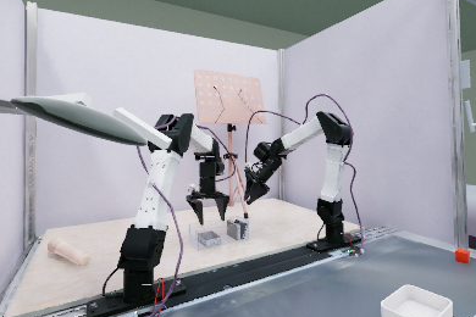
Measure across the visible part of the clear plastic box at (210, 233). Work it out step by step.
Physical size ~ 20.9 cm
Edges: (189, 238), (248, 227)
Apparent size = sqrt((248 - 189)**2 + (238 - 227)**2) = 60 px
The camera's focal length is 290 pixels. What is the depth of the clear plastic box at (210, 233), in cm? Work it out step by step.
Distance from the camera = focal length * physical size / apparent size = 290 * 20.9 / 60 = 101.0 cm
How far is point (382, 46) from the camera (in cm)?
118.2
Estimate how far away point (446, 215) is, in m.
0.975
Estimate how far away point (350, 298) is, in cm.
64.7
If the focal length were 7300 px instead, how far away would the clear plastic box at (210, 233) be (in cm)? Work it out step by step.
Distance from the camera = focal length * physical size / apparent size = 7300 * 20.9 / 60 = 2542.8 cm
